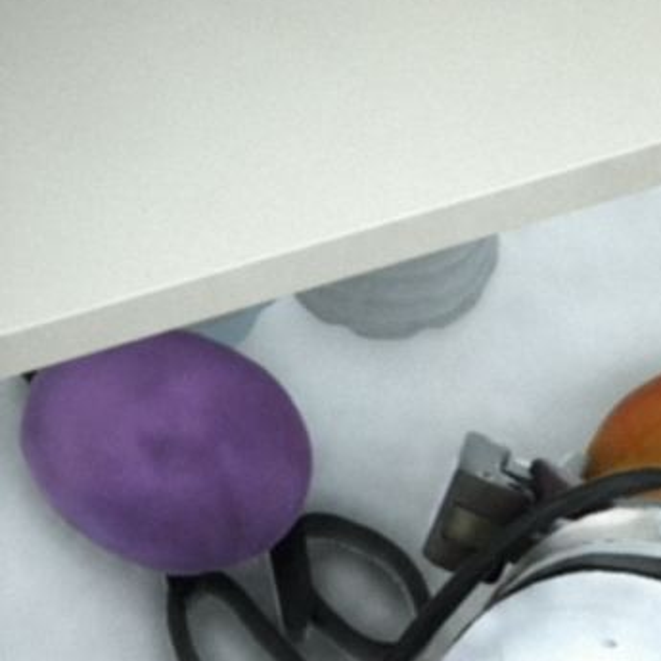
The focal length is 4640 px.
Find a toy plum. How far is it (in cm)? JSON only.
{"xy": [156, 422], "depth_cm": 134.0}
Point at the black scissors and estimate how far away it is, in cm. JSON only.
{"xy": [292, 548], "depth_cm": 138.1}
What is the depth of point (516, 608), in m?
1.07
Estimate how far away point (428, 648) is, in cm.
137.2
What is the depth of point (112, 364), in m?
1.35
